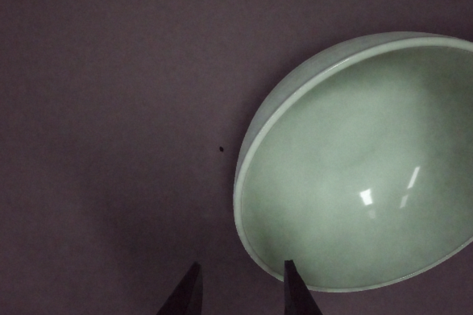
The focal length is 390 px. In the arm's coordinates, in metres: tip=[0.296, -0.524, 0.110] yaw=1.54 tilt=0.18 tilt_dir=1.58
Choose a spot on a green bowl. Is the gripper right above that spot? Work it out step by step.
Green bowl: pixel (396, 180)
Spot straight below the gripper: (234, 208)
Error right in the image ≈ 0.100 m
Error up in the image ≈ -0.033 m (as if seen from straight overhead; perspective puts the point's pixel above the landing spot)
Image right, in the arm's axes = (cos(yaw), sin(yaw)) = (cos(1.54), sin(1.54)) = (0.031, 1.000)
Image up, in the arm's axes = (-sin(yaw), cos(yaw)) = (-1.000, 0.031)
Move = error right × image right + error up × image up = 0.100 × (0.031, 1.000) + (-0.033) × (-1.000, 0.031) = (0.036, 0.099) m
New position = tip + move = (0.296, -0.524) + (0.036, 0.099) = (0.332, -0.425) m
Length of the move = √(0.036² + 0.099²) = 0.105 m
Lined up (within 0.02 m)? 0.105 ≥ 0.02, so no
